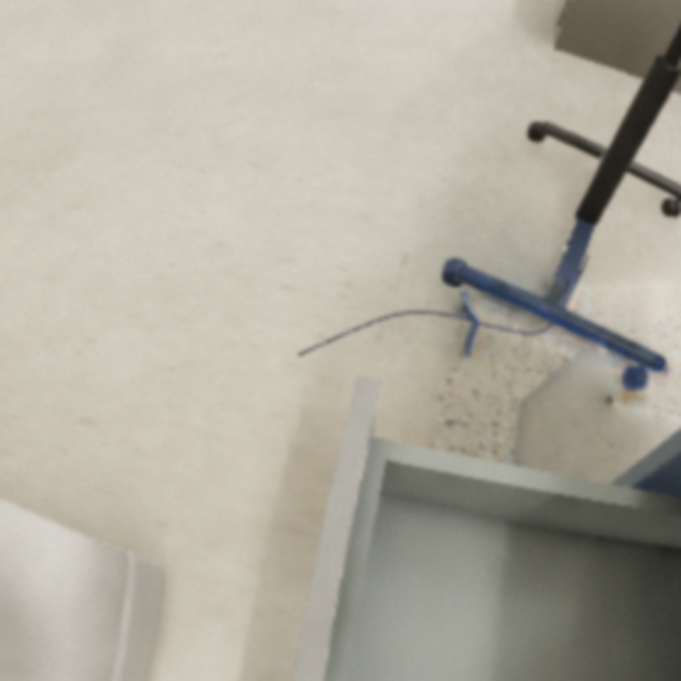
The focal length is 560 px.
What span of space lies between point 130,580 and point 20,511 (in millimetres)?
170

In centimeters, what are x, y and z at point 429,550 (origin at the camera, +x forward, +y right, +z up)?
(45.7, 7.3, -18.2)

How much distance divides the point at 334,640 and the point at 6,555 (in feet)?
1.439

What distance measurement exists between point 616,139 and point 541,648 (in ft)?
2.901

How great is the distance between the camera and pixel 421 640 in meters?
0.415

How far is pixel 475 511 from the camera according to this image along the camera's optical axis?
469 millimetres

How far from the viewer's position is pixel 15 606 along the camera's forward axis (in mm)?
483

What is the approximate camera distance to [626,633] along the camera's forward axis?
407 millimetres

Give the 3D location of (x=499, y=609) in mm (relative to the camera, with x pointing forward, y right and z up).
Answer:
(427, 130, -230)

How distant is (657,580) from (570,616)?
0.331 ft

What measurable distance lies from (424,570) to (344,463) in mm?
145

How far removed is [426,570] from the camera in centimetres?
44.8

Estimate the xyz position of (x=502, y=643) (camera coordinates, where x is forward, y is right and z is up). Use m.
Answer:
(0.410, 0.128, -0.256)

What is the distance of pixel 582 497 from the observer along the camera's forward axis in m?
0.392

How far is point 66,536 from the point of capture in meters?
0.579

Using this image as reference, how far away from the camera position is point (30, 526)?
1.877 ft

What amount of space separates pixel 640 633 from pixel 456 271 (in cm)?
73.9

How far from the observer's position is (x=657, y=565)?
440mm
